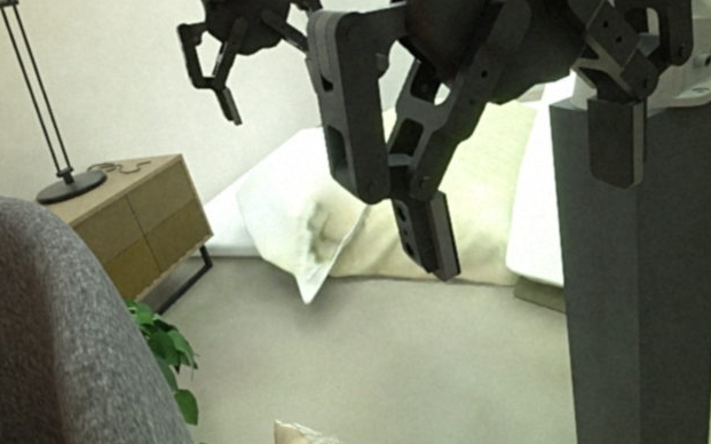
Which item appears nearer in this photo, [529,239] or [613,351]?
[613,351]

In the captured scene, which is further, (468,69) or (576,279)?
(576,279)

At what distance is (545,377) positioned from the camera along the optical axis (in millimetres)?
1283

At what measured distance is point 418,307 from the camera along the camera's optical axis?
5.401ft

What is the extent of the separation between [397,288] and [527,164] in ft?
2.06

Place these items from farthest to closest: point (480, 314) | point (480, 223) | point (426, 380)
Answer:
point (480, 223) → point (480, 314) → point (426, 380)

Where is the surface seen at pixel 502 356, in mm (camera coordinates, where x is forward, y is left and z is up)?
(1377, -373, -343)

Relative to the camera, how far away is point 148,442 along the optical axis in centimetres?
35.3

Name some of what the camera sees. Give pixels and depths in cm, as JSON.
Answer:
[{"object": "pillow", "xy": [283, 201], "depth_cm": 192.6}, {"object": "lamp", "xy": [92, 179], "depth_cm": 188.1}]

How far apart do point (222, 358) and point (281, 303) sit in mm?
286

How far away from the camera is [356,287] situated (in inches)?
71.87

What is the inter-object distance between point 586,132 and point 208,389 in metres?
1.26

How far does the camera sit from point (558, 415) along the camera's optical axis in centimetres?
117.7

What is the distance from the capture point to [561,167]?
72.9cm

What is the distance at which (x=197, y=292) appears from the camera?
2.06 meters

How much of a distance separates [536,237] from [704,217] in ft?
2.99

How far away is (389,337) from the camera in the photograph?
5.091 ft

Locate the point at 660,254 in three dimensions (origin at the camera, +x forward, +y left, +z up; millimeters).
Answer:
(672, -378, -41)
